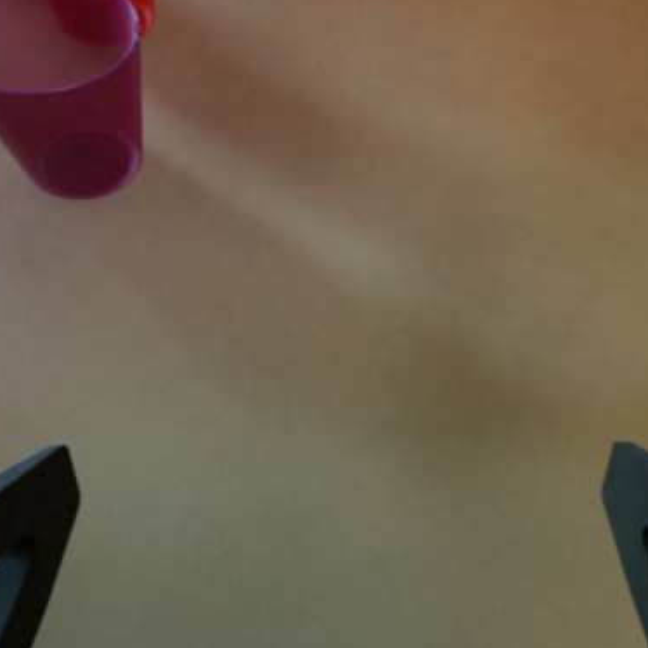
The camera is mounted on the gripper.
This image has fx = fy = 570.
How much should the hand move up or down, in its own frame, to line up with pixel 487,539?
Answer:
down by 12.7 centimetres
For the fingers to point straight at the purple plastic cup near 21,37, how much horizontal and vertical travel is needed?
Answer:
left by 15.0 centimetres / up by 6.3 centimetres
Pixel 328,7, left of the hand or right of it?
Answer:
left
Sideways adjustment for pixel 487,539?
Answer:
right by 5.7 centimetres
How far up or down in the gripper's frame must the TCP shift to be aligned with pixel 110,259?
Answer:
down by 3.4 centimetres
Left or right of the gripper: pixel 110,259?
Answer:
left
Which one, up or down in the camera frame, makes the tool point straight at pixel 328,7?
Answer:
up
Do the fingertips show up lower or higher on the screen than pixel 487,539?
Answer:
higher
